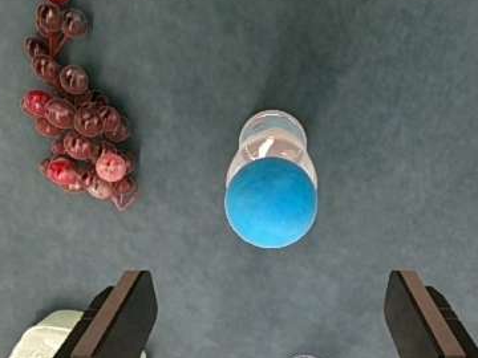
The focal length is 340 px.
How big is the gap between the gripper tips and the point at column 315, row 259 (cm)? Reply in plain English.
Distance from the fingertips to the point at column 315, row 259: 23.9 cm.

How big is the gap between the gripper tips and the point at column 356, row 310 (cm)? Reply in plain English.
Distance from the fingertips to the point at column 356, row 310: 29.8 cm.

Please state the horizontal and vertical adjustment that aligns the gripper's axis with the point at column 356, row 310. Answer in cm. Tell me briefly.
Move the gripper 9.5 cm right and 20.1 cm down.

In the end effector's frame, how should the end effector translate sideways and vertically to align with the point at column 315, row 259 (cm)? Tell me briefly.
The gripper should go 4.3 cm right and 12.8 cm down.

